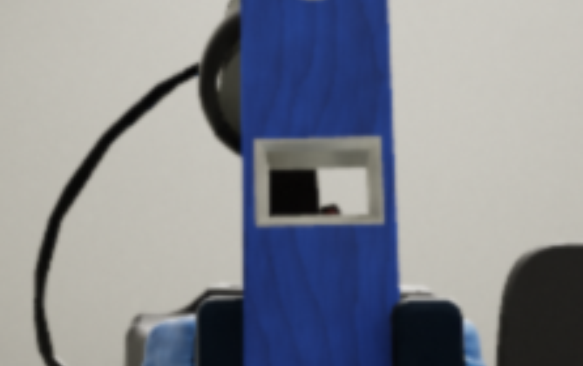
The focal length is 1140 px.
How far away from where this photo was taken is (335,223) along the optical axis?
17.6 centimetres

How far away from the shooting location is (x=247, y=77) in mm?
182

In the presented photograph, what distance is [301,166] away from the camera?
18.9 centimetres

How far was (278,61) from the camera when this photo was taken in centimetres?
18.2

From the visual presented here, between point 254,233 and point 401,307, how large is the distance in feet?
0.083

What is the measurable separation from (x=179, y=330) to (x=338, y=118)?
0.044m

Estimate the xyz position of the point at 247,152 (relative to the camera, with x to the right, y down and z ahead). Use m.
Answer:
(-0.007, -0.005, 0.179)

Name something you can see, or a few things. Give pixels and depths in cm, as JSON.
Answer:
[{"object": "blue bar", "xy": [333, 111], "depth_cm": 18.0}]

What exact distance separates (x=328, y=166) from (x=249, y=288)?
0.028m

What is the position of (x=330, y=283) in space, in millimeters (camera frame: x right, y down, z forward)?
(6, 15, 174)

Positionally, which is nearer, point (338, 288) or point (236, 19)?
point (338, 288)

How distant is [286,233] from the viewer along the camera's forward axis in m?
0.176

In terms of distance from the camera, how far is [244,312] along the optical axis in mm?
173

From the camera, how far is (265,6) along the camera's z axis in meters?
0.185

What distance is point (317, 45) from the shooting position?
18.3cm

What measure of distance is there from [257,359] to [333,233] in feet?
0.074
